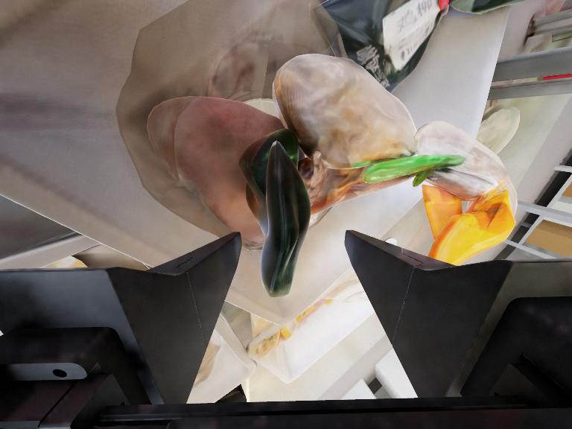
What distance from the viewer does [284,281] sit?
10.5 centimetres

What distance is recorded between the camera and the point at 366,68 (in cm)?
27.3

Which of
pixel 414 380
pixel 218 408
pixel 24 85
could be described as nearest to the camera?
pixel 218 408

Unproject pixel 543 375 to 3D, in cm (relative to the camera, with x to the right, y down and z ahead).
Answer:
(5.0, 3.1, 3.4)

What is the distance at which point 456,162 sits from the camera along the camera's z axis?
17.8cm

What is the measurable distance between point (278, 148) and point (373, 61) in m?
0.287

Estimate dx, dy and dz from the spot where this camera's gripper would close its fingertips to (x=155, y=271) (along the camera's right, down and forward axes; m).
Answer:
(-0.047, 0.003, -0.053)

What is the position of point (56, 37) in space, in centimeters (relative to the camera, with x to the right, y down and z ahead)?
(-11.9, -9.2, 9.1)

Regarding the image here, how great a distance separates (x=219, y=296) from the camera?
0.079 m

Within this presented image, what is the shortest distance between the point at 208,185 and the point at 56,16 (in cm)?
16.8

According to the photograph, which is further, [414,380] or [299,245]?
[299,245]

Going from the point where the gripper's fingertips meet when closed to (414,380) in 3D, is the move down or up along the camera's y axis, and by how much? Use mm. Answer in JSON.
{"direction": "down", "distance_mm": 42}

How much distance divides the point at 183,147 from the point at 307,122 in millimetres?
148

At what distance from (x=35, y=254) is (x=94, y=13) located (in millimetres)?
168

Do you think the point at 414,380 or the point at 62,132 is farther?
the point at 62,132

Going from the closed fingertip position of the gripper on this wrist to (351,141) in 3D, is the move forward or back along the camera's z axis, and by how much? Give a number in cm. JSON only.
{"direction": "forward", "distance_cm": 7.2}

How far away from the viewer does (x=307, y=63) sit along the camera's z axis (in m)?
0.177

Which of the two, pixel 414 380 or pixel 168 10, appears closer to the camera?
pixel 414 380

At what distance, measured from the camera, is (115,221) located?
12.6 cm

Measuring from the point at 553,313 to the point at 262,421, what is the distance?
5.6 cm

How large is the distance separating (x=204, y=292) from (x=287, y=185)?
0.203 ft

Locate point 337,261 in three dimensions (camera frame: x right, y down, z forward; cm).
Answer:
(9.2, 8.4, 31.7)

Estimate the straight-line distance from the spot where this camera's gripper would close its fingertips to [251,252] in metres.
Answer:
0.235

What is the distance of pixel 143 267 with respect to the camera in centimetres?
28.6

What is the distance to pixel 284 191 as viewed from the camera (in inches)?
3.58

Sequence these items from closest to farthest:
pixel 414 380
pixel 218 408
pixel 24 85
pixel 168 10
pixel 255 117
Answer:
1. pixel 218 408
2. pixel 414 380
3. pixel 24 85
4. pixel 168 10
5. pixel 255 117

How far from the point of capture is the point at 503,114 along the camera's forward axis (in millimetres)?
587
